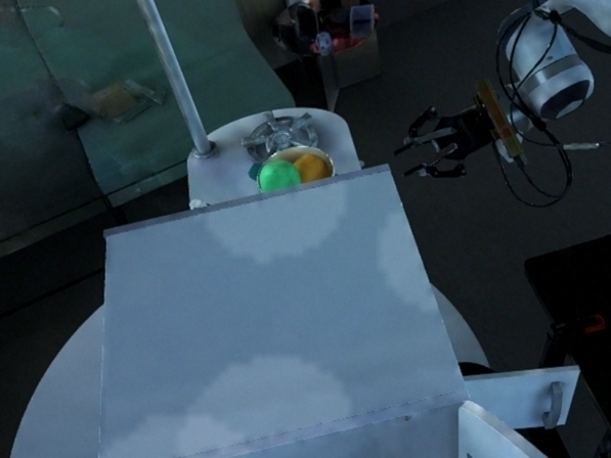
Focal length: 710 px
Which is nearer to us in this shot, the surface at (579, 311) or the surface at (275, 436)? the surface at (275, 436)
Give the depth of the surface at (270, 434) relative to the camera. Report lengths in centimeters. 52.7 centimeters
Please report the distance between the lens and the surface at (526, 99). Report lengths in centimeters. 116.8 centimeters
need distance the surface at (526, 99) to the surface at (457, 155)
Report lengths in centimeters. 14.6 centimeters
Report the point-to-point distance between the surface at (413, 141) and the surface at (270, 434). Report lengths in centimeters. 77.6 centimeters
